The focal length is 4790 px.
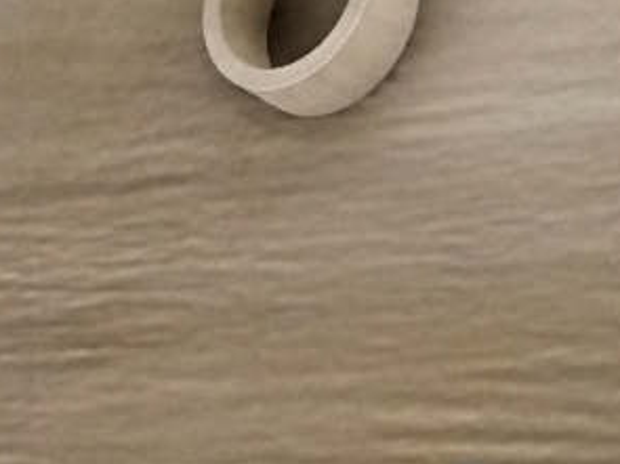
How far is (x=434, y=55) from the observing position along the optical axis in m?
0.90

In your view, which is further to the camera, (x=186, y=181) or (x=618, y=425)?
(x=186, y=181)

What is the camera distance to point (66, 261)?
3.073ft

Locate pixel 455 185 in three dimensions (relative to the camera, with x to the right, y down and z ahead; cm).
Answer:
(2.7, -0.8, 88.1)

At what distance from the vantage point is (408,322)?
2.876 feet

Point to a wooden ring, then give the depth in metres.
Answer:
(358, 68), 0.895 metres

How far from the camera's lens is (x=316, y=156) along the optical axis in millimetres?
905

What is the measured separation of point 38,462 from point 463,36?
0.12m

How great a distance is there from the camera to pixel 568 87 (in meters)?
0.87

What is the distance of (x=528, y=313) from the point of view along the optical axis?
0.86 metres

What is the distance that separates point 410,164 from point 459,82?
0.69 inches

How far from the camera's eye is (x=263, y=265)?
0.90 meters

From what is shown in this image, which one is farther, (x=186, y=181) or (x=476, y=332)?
(x=186, y=181)

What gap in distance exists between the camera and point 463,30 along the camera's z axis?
0.89 metres

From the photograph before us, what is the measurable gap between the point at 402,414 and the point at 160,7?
0.12 m

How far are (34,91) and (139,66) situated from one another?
0.090 ft

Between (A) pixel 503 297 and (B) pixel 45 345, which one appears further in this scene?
(B) pixel 45 345

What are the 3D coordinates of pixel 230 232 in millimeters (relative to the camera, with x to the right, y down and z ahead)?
(-15, 0, 912)
